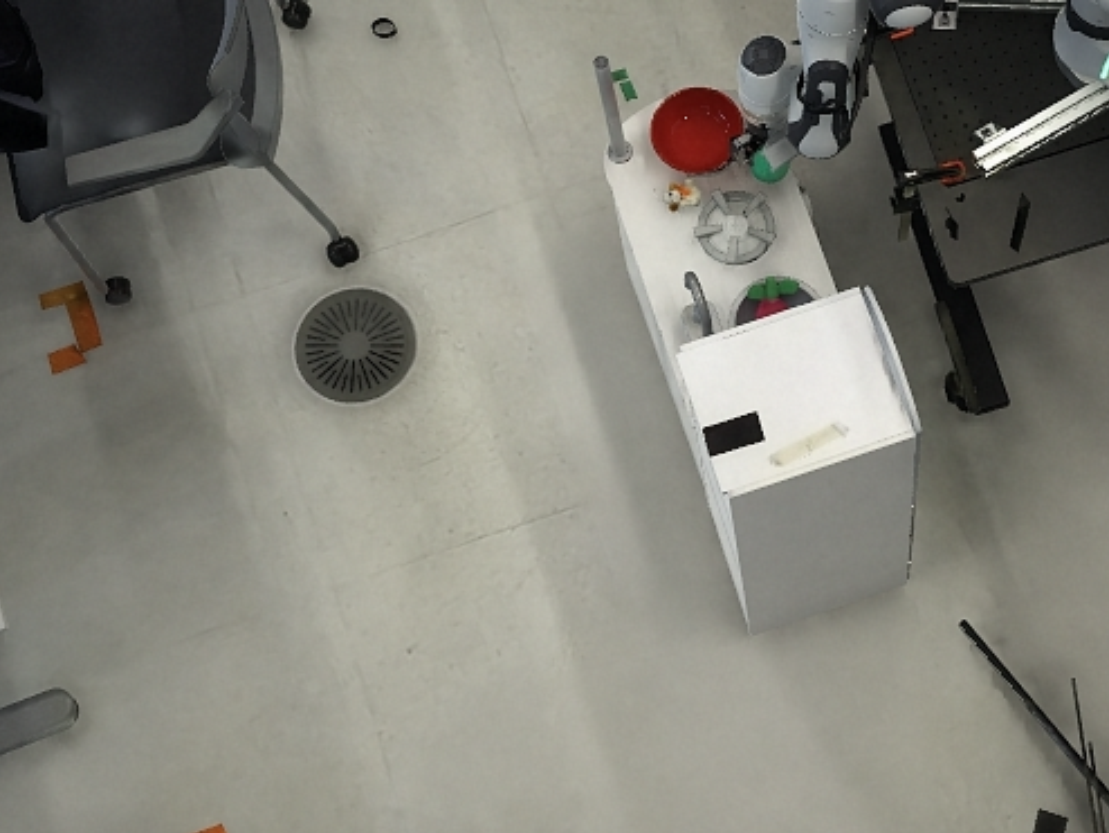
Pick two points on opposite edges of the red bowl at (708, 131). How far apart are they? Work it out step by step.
Real size ≈ 14.9 cm
Edges: (675, 169), (715, 90)
Size in the image = sqrt((715 - 675)^2 + (169 - 90)^2) = 89 px
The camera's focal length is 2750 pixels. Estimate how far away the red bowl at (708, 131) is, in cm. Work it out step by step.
Depth = focal length * real size / size in the image = 2750 * 14.9 / 89 = 460.4 cm
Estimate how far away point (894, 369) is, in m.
4.128
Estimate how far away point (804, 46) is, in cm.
410.8
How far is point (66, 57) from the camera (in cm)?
484.7
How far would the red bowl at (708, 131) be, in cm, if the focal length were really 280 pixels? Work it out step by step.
Depth = focal length * real size / size in the image = 280 * 14.9 / 89 = 46.9 cm
